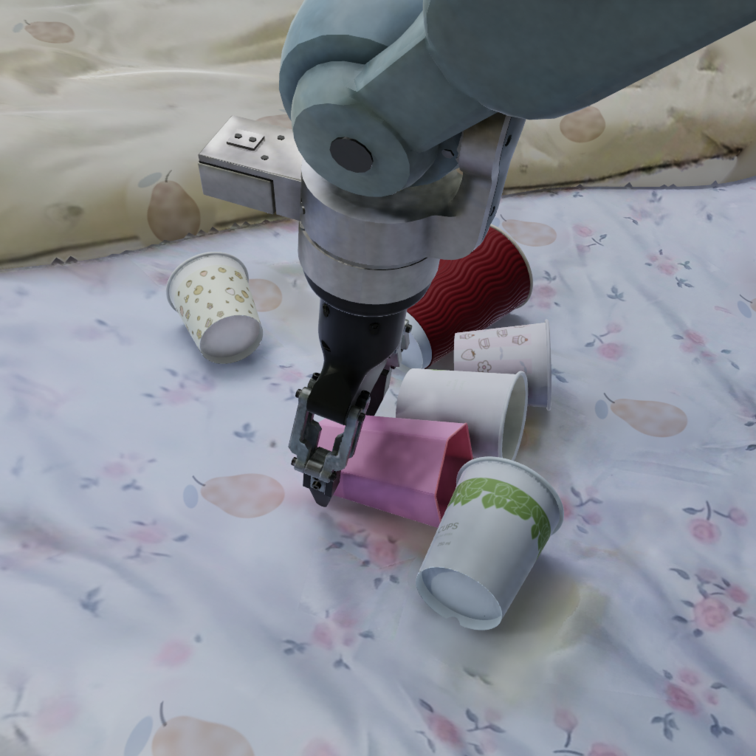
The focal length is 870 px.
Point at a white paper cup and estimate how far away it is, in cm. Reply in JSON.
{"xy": [472, 571], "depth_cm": 48.3}
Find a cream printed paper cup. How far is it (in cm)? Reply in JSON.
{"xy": [206, 288], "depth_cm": 69.4}
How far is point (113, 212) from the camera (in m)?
0.815
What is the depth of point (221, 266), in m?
0.711
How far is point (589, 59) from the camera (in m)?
0.271
